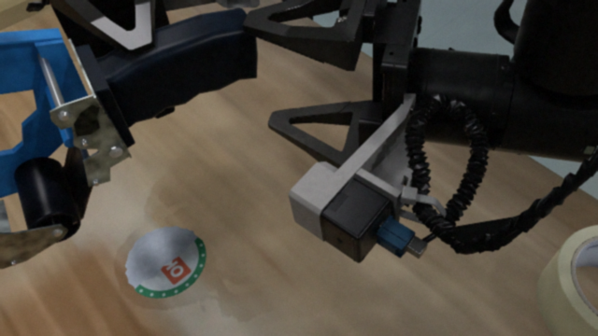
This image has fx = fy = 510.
Operator: Measure how much further back the spot at <20, 63> is relative to the spot at <555, 17>.
[a] 2 cm [b] 6 cm [c] 11 cm [d] 4 cm
Robot: b
Operator: Measure how much further back the spot at <323, 9> is relative to the spot at <576, 38>.
[a] 21 cm [b] 15 cm [c] 11 cm [d] 8 cm
Robot: d
Operator: How far does the camera sit from the spot at <216, 56>?
[a] 14 cm [b] 20 cm [c] 45 cm [d] 30 cm
Robot: d
